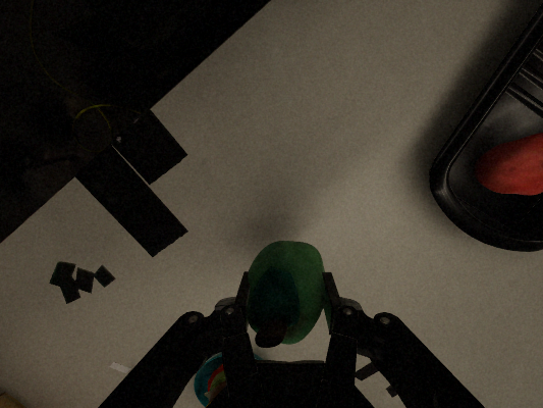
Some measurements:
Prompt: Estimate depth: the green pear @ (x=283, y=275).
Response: About 13.9cm

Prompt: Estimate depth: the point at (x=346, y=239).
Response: About 24.0cm

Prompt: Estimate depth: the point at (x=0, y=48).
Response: About 90.5cm

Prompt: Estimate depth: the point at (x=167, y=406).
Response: About 10.0cm

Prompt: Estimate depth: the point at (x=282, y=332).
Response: About 11.2cm

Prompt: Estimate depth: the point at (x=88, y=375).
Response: About 29.4cm

